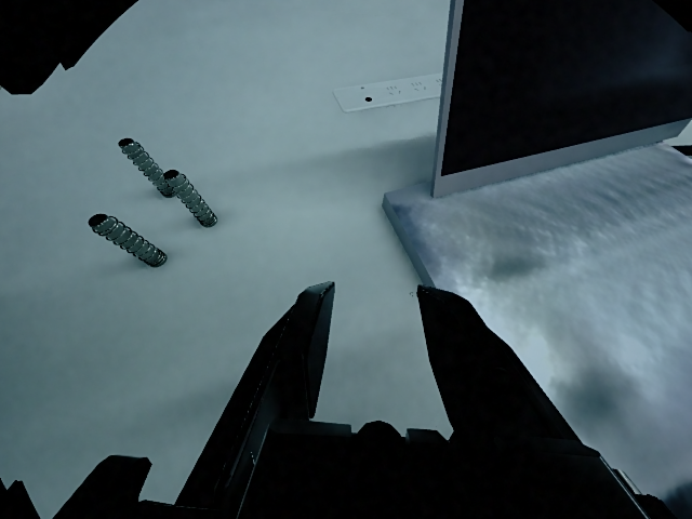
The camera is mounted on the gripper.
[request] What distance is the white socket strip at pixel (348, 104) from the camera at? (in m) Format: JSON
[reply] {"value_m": 0.33}
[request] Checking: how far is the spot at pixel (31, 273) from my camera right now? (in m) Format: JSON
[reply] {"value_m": 0.20}
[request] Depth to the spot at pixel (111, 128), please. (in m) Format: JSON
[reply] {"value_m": 0.30}
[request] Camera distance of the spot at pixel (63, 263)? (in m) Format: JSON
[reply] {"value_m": 0.21}
